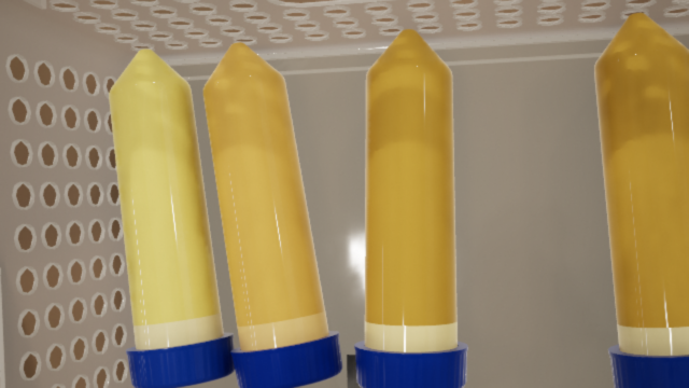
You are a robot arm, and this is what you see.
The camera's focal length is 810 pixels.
The camera is separated from the test tube at <406, 253> by 23.5cm.
Taking depth into account, pixel <638, 279> and pixel <277, 135> are 11.4cm apart.
Seen from the camera, pixel <613, 142> lies at a depth of 23.0cm.
Pixel <389, 352> sits 23.2cm from the camera.
The z-distance from the camera to pixel <208, 319> is 25.5cm.
The range from the camera to pixel <638, 279> is 22.3cm.
